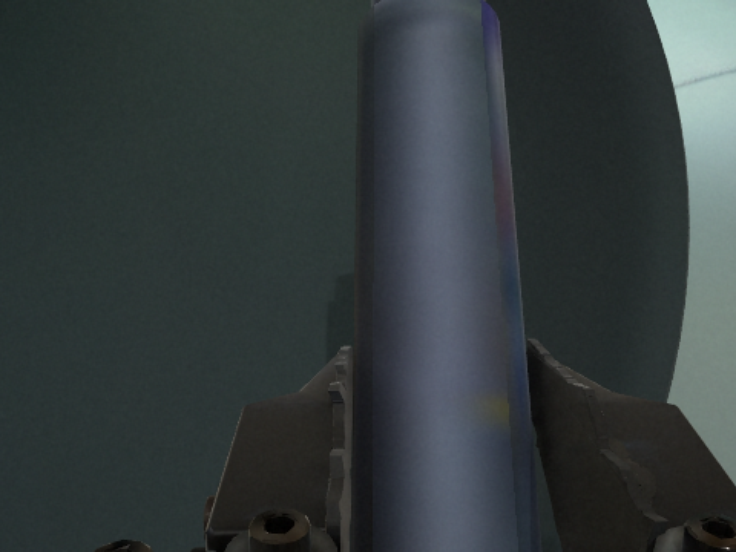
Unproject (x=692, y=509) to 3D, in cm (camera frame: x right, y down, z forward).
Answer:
(3.1, 2.2, 8.2)

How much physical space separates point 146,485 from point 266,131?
0.369ft

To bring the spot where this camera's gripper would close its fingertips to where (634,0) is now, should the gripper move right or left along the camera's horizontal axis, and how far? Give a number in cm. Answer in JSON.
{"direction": "right", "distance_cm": 4.7}

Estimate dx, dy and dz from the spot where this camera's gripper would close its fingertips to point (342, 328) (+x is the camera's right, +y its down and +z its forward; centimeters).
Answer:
(-1.8, 0.2, 10.6)

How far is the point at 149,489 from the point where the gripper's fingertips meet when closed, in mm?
125

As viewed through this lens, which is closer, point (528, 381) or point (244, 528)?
point (244, 528)

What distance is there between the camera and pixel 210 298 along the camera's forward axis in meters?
0.253

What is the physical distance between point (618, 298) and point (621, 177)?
28 millimetres

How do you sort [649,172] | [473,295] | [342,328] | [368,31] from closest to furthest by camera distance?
[473,295] < [368,31] < [649,172] < [342,328]

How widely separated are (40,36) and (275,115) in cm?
8.3

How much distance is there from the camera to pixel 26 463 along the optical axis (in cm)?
23.6

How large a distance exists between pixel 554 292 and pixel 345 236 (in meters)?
0.073

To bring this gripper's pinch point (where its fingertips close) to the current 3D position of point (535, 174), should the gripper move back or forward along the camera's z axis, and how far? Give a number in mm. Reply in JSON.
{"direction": "forward", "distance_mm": 83}

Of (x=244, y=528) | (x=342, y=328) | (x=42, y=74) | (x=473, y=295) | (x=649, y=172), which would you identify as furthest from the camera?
(x=42, y=74)

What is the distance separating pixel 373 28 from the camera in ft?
0.482

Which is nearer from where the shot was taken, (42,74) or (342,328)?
(342,328)

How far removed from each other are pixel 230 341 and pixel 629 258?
120 mm

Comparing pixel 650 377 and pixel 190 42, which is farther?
pixel 190 42

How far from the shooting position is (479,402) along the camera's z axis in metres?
0.119

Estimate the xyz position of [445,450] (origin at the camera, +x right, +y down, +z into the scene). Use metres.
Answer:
(0.010, 0.023, 0.116)

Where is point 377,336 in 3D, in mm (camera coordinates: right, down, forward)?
(1, 9, 126)

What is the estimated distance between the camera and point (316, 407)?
0.104 m

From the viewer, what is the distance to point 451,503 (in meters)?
0.113

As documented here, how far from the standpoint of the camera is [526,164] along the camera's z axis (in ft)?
0.746

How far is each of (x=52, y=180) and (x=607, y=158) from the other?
168 mm

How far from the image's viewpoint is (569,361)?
0.187 meters

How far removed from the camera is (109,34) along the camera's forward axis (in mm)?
283
